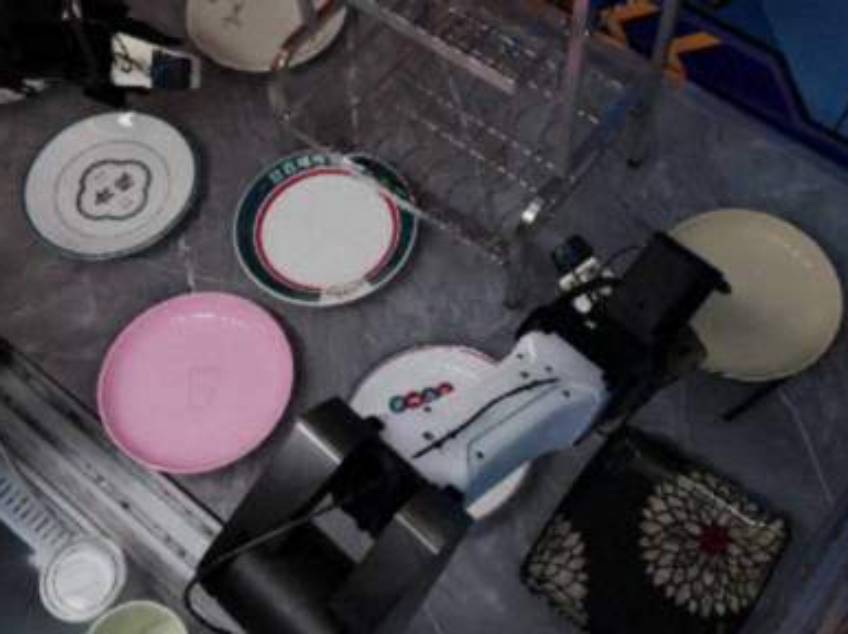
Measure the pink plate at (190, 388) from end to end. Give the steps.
Actual size: about 19.6 cm
Edge pixels: (99, 383), (292, 383)
Size in pixels = 292 - 99 = 193 px
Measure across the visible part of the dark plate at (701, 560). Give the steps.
Actual size: about 19.5 cm
Edge pixels: (561, 498), (748, 617)
Size in pixels = sqrt((748 - 561)^2 + (617 - 498)^2) = 222 px
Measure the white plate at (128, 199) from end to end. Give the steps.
Actual size: about 20.0 cm
Edge pixels: (22, 184), (197, 184)
Size in pixels = 197 - 22 = 175 px
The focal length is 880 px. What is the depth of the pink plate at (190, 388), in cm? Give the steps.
Depth = focal length * actual size / size in pixels = 880 * 19.6 / 193 = 89.4 cm
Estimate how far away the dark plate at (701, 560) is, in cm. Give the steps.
Depth = focal length * actual size / size in pixels = 880 * 19.5 / 222 = 77.3 cm
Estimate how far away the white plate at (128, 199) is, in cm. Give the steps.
Depth = focal length * actual size / size in pixels = 880 * 20.0 / 175 = 100.6 cm
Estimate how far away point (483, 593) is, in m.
0.823
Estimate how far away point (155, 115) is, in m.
1.014
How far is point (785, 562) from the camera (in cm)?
82.6
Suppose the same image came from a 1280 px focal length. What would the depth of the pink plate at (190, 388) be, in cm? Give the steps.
Depth = focal length * actual size / size in pixels = 1280 * 19.6 / 193 = 130.0 cm
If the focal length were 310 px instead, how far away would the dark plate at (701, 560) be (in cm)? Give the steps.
Depth = focal length * actual size / size in pixels = 310 * 19.5 / 222 = 27.2 cm
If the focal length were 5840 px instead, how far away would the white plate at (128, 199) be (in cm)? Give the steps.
Depth = focal length * actual size / size in pixels = 5840 * 20.0 / 175 = 667.4 cm
